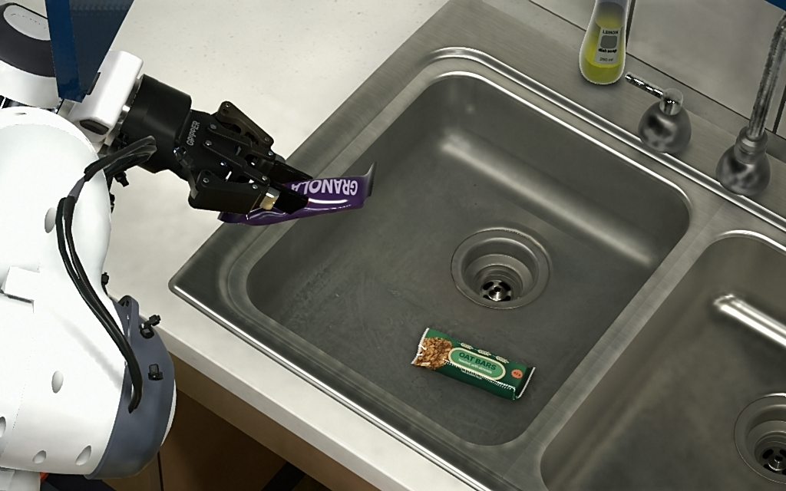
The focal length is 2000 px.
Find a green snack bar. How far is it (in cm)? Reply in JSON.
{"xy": [475, 373], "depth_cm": 219.5}
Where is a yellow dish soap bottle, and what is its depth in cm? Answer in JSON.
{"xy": [609, 37], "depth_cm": 225.0}
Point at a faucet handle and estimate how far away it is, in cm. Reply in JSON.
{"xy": [673, 98], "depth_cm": 221.1}
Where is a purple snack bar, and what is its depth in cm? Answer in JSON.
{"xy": [321, 193], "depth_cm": 175.0}
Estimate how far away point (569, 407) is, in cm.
205.4
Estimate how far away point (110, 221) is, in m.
1.352
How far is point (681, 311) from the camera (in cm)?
223.1
